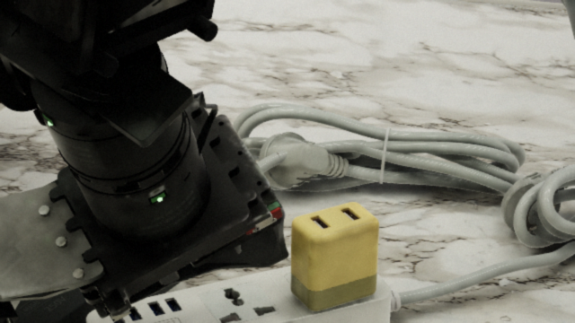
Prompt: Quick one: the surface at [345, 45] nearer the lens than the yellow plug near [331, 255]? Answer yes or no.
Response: no

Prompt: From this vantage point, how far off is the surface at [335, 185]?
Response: 111.4 cm

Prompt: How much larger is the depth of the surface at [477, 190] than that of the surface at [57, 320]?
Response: 18.5 cm

